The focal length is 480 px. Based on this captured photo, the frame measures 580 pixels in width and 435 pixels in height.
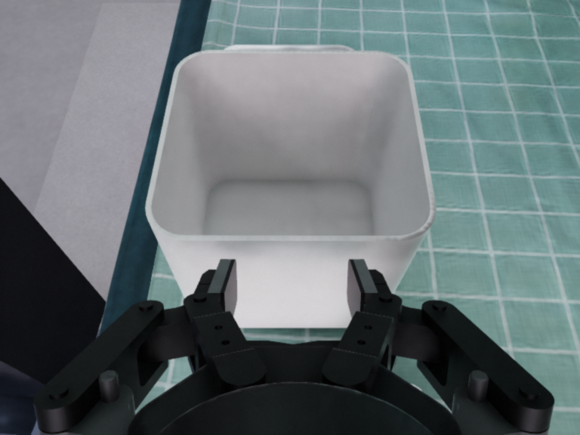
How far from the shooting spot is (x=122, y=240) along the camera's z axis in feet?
1.27

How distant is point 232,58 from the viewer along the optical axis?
30.9 cm

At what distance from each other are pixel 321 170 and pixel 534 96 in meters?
0.24

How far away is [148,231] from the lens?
1.285ft

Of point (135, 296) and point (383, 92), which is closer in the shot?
point (383, 92)

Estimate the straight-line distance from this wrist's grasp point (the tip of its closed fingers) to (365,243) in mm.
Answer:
43

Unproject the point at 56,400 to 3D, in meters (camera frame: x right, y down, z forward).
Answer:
(-0.060, 0.047, 0.123)

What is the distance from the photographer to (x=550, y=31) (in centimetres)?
52.7

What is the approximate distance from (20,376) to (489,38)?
0.63m

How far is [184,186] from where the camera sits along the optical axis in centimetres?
31.9

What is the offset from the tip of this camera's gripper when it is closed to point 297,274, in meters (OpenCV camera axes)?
(0.003, 0.002, 0.048)

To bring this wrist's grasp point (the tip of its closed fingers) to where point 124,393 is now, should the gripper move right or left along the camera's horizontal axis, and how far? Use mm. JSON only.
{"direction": "left", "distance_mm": 48}

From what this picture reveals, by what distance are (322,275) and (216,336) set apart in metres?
0.13

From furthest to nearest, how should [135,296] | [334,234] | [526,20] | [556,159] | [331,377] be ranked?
1. [526,20]
2. [556,159]
3. [334,234]
4. [135,296]
5. [331,377]

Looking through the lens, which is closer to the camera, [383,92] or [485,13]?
[383,92]

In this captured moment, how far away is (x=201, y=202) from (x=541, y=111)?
1.104 feet

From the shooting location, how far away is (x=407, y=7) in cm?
54.7

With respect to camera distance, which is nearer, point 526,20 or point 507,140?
point 507,140

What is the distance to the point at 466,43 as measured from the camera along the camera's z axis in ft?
1.69

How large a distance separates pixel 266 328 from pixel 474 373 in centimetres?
22.7

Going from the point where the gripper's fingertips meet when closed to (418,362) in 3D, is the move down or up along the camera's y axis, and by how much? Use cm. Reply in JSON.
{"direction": "down", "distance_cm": 2.4}

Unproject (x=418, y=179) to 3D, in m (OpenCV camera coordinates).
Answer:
(0.072, -0.021, 0.267)

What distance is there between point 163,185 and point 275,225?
13.9cm

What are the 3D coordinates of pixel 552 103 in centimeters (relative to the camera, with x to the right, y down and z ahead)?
(25.7, -11.1, 46.8)

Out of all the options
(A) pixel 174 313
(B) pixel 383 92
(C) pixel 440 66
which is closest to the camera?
(A) pixel 174 313

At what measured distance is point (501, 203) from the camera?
0.41 m

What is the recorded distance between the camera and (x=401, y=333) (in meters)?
0.17
